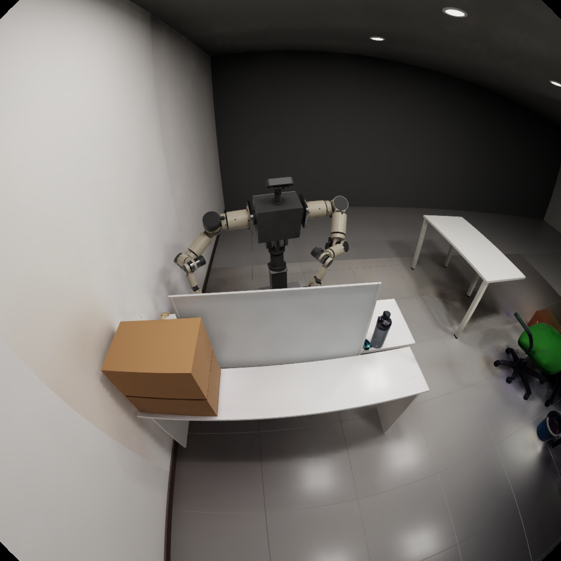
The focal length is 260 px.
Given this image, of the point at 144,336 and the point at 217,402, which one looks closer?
the point at 144,336

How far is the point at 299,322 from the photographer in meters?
1.178

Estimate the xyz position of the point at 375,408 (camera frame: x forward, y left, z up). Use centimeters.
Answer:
(176.5, -72.5, -97.6)

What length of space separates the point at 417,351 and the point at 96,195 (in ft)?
8.547

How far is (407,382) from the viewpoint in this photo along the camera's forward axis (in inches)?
47.22

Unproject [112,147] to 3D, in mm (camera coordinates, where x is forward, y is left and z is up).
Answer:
(1018, 839, 664)

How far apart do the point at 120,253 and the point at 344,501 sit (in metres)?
1.978

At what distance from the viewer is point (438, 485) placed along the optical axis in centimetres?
120.3

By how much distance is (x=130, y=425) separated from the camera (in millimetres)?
1049

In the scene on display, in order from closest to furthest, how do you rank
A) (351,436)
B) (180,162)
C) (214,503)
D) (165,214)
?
1. (214,503)
2. (351,436)
3. (165,214)
4. (180,162)

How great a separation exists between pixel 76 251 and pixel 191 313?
1.848 ft

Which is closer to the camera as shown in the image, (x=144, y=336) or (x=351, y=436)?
(x=144, y=336)

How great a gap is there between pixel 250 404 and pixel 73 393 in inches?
31.38

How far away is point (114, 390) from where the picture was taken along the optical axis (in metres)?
0.991

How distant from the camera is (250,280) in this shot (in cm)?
303.6

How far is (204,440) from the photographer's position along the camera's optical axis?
161.0 cm

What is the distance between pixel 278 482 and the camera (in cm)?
137.7
